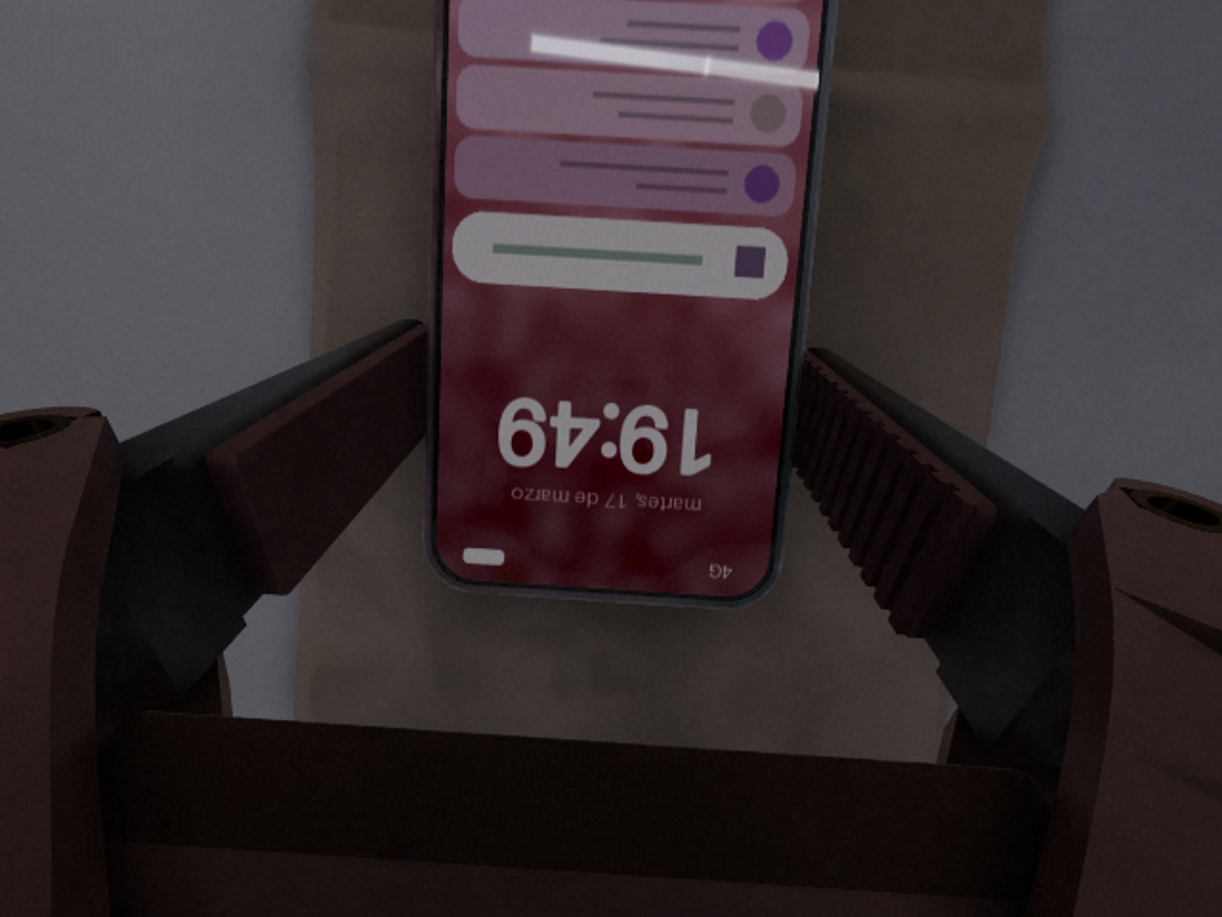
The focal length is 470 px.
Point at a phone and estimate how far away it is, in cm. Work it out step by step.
Position in the image: (558, 465)
Endpoints: (427, 297), (809, 305)
Apparent span = √((809 − 427)² + (305 − 297)²) = 382 px
True span ≈ 7.4 cm
Distance from the camera = focal length × true span ÷ apparent span = 470 × 7.4 ÷ 382 = 9.1 cm
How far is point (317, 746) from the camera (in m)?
0.02
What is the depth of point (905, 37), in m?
0.13
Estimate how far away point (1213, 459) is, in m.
0.14
